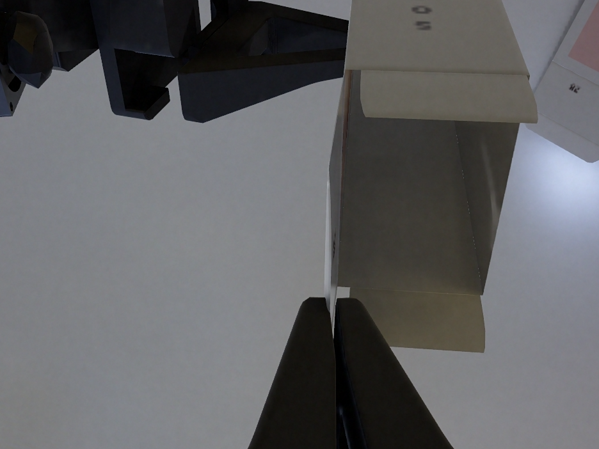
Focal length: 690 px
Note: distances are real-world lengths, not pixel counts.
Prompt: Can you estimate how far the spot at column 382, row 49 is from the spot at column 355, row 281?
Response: Estimated: 1.9 inches.

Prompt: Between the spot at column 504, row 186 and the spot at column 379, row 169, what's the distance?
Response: Approximately 2.1 inches.

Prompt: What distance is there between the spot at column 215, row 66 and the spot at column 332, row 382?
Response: Close to 6.7 inches.

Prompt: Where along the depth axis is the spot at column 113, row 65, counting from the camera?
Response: 9.1 inches.

